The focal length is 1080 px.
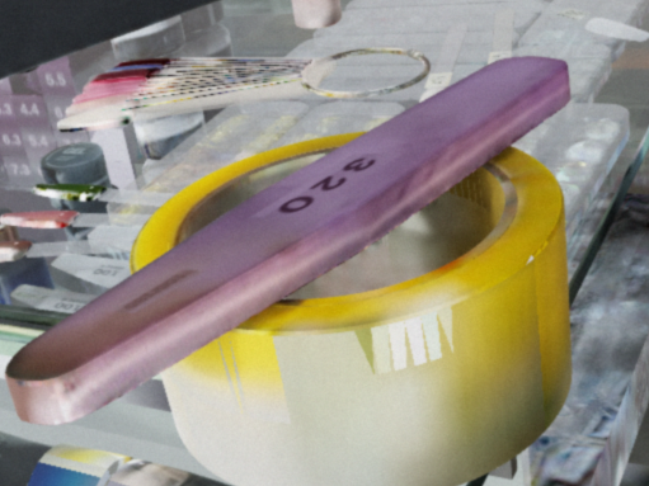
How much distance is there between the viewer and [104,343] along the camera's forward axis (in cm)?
21.3

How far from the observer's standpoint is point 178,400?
10.38 inches

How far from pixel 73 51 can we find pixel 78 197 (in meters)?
0.31

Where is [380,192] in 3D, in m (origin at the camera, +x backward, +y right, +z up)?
(-0.256, 0.012, 0.012)

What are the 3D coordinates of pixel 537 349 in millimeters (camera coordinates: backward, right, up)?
(-254, 47, -24)

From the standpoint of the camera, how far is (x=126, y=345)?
0.699 feet

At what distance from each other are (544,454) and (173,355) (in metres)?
0.42

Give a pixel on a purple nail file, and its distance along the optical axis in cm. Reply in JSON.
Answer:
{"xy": [366, 180], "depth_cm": 26.2}

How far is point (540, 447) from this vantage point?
60.8cm

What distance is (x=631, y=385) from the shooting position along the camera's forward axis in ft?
2.15

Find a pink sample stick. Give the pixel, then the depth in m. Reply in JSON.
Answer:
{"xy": [33, 217], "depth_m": 0.413}

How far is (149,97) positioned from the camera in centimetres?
49.8

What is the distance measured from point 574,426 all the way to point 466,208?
13.85 inches

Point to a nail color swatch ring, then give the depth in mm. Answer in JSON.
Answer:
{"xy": [126, 84], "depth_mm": 519}

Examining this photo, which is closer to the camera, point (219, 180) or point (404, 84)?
point (219, 180)

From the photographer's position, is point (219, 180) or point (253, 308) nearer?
point (253, 308)

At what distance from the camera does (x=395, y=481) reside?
24.7cm

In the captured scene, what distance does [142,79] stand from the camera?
524 millimetres

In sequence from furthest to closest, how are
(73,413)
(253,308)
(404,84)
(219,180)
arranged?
1. (404,84)
2. (219,180)
3. (253,308)
4. (73,413)

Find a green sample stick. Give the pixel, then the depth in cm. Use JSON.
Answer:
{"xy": [86, 192], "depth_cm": 42.7}
